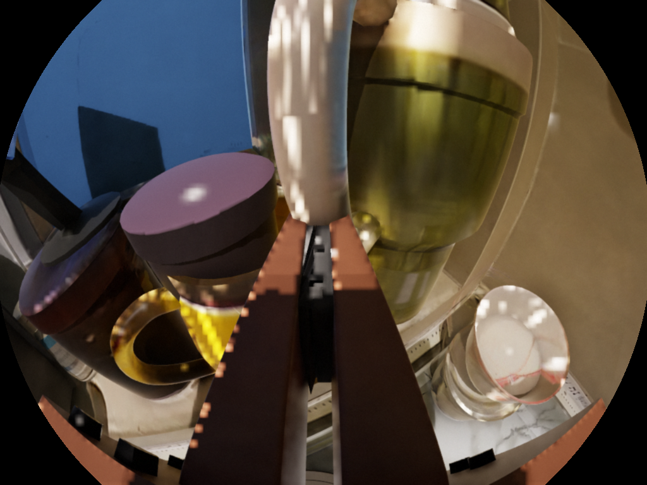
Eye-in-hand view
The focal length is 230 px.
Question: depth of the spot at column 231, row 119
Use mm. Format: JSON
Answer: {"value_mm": 135}

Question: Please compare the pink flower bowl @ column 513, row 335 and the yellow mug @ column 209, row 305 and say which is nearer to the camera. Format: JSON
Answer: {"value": "yellow mug"}

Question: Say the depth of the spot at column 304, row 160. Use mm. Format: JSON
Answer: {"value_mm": 38}

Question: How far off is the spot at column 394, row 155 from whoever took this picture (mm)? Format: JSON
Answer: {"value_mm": 65}

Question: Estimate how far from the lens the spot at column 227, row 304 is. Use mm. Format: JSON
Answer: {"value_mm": 65}

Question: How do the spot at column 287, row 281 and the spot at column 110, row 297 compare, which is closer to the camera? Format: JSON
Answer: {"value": "spot at column 287, row 281"}

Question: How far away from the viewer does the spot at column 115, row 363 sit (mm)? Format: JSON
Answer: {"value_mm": 65}

